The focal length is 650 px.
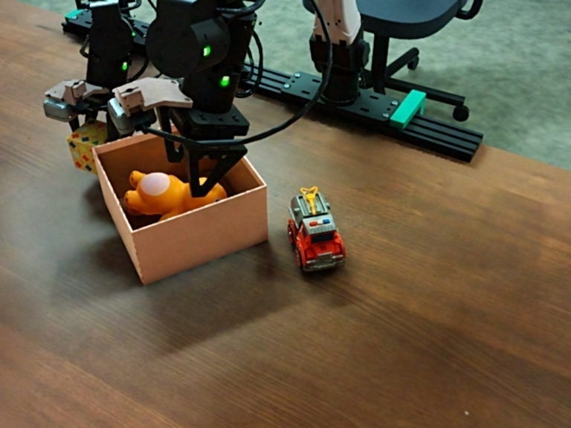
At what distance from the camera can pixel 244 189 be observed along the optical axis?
93.5cm

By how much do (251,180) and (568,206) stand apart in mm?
467

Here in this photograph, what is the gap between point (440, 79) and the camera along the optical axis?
100.43 inches

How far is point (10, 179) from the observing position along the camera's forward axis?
1.017 meters

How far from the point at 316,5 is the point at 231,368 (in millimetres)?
418

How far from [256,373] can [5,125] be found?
66.1 cm

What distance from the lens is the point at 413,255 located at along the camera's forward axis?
2.935 feet

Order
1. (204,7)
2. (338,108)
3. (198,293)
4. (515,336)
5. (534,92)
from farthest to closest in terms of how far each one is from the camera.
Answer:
(534,92) → (338,108) → (198,293) → (515,336) → (204,7)

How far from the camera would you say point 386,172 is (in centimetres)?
101.8

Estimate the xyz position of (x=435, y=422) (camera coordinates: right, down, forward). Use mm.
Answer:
(164, 229, 718)

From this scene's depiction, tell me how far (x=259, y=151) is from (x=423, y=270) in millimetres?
341

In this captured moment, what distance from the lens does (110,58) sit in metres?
0.851

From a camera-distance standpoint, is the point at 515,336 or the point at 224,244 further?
the point at 224,244

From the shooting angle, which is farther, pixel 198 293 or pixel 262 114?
pixel 262 114

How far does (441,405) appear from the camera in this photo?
0.733 m

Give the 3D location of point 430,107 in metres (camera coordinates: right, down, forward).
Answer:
(0.534, -0.394, 2.417)

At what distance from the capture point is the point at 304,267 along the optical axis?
855mm

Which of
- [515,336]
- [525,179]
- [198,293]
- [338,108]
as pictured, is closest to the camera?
[515,336]

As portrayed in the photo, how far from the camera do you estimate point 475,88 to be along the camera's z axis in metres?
2.504

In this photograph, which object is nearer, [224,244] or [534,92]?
[224,244]

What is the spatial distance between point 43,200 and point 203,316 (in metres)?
0.338

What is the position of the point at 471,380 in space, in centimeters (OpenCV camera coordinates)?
(21.4, 19.2, 75.5)

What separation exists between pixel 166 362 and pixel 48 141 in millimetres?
496
